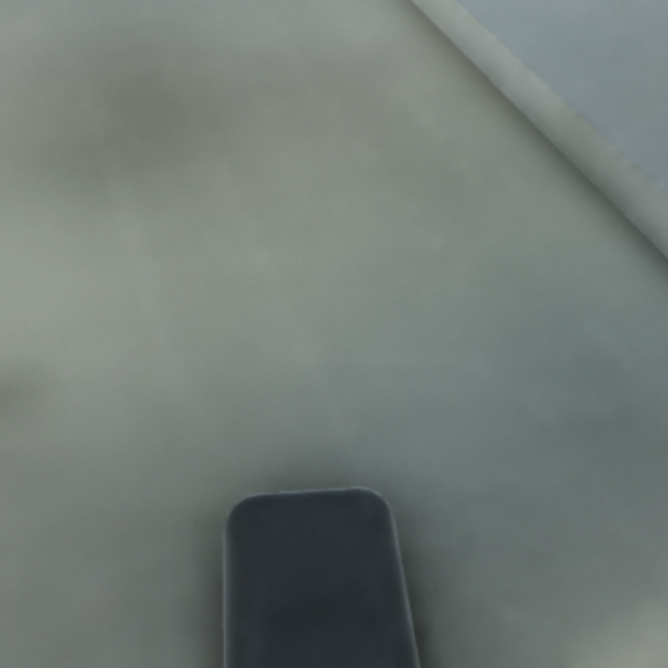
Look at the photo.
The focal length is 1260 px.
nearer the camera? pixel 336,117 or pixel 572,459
Pixel 572,459

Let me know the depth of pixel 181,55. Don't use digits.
Three hundred forty-five millimetres

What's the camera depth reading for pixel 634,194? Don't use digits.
Two hundred sixty-five millimetres

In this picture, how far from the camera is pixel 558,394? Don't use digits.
Two hundred twenty-two millimetres

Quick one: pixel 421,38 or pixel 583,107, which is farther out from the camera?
Pixel 421,38

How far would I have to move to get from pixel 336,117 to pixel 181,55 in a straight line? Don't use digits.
Fifty-eight millimetres

